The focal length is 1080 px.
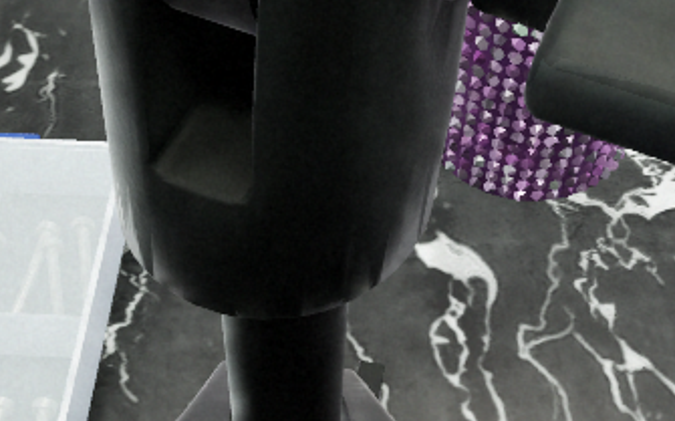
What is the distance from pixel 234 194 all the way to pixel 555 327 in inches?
12.64

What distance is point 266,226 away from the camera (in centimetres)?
5.8

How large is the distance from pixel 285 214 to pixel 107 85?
0.012m

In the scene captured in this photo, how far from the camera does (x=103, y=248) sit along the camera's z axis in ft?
1.145

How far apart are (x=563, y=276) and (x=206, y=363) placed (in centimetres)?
12.7

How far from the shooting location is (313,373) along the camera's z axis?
0.083 m

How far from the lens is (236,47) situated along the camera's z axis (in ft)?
0.208

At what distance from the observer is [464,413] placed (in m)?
0.344

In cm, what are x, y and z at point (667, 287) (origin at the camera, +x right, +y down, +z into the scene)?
(11.4, 2.7, 37.7)

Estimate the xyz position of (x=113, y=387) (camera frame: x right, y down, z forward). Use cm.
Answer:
(-7.3, 5.8, 34.8)

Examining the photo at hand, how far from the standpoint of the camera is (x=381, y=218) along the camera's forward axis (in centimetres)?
6.1

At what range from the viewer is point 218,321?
0.366m

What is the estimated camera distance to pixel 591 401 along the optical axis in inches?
13.68

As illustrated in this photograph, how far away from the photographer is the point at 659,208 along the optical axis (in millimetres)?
400

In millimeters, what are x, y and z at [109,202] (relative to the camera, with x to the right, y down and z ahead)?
(-76, -3, 361)

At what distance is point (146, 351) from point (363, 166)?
31.2 cm
